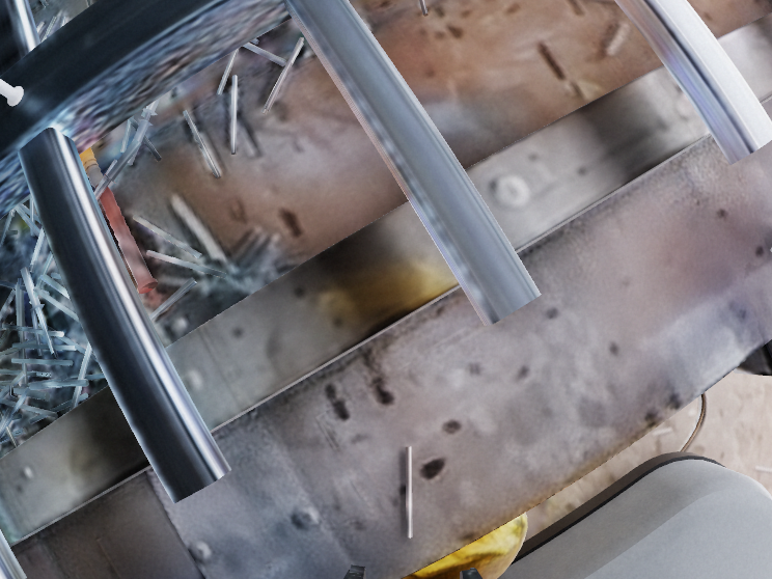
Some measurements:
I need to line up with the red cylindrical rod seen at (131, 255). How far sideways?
13.5 centimeters left
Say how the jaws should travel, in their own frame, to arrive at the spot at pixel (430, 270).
0.9 centimeters right, 5.1 centimeters up, 10.9 centimeters forward
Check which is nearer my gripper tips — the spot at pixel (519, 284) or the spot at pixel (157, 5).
The spot at pixel (519, 284)
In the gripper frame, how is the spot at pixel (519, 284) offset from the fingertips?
3.6 centimeters right, 5.4 centimeters up, 7.3 centimeters forward
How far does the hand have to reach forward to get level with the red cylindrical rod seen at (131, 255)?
Approx. 14.4 centimeters
